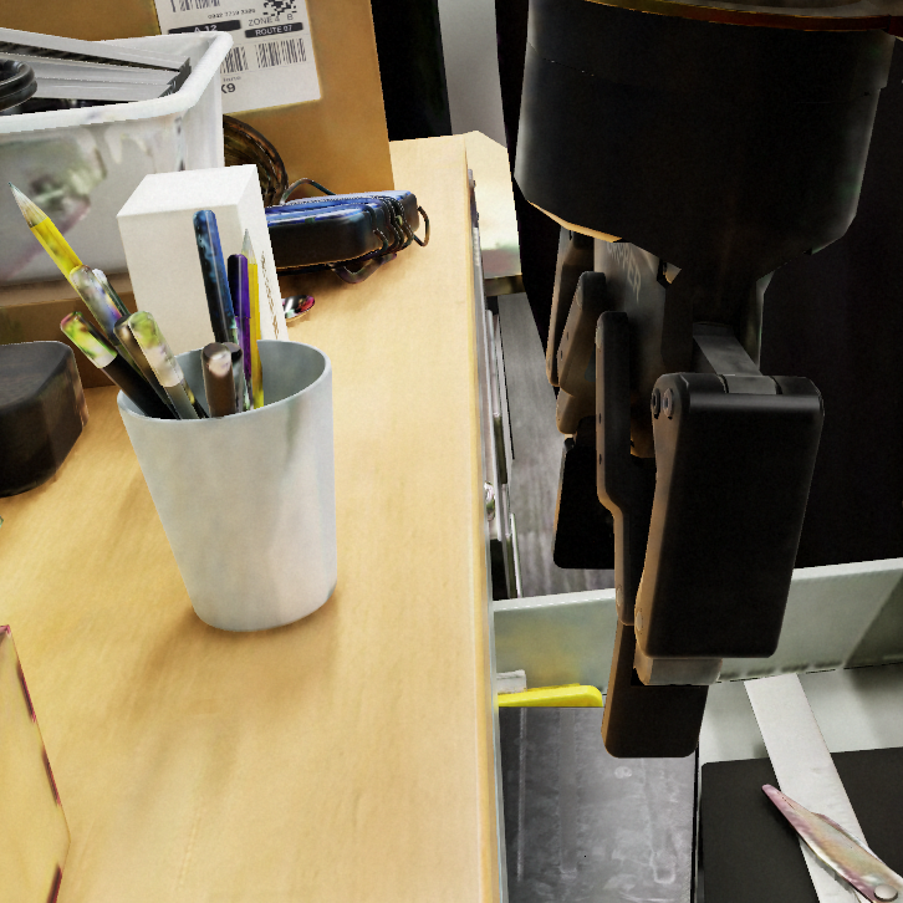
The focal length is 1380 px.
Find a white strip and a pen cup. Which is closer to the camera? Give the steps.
White strip: pixel (819, 784), depth: about 59.5 cm
Pen cup: pixel (224, 541), depth: about 49.8 cm
Comparison: 49.8 < 59.5
Closer to the camera: pen cup
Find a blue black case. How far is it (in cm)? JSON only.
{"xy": [368, 218], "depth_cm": 85.8}
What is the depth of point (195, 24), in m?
0.989
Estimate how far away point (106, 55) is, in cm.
85.5
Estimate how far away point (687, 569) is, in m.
0.262
